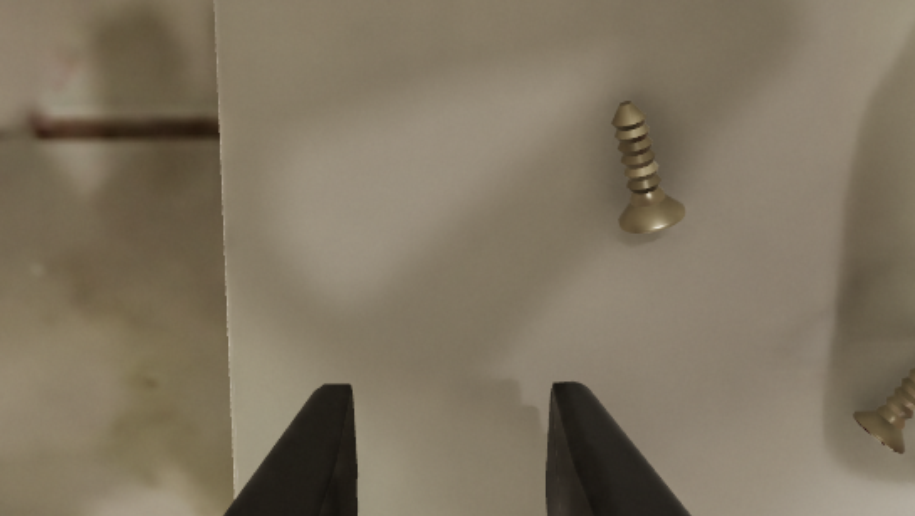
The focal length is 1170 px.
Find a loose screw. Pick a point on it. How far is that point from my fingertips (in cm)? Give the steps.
Where the fingertips would meet: at (451, 433), depth ≈ 11.1 cm
Loose screw: at (650, 210), depth ≈ 13.5 cm
Ahead = object depth - fingertip depth = 13.5 - 11.1 = 2.4 cm
Right of the fingertips ≈ 2.3 cm
Down from the fingertips ≈ -2.0 cm
Total distance = √(ahead² + right² + down²) = √(2.4² + 2.3² + (-2.0)²) = 3.9 cm
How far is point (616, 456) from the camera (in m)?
0.09
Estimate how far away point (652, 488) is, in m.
0.08
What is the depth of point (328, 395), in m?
0.10
